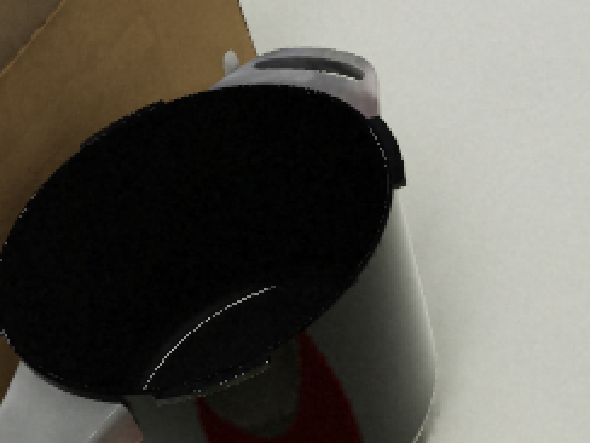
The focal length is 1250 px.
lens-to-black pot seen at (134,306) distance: 409mm
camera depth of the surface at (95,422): 306mm
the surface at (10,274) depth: 354mm
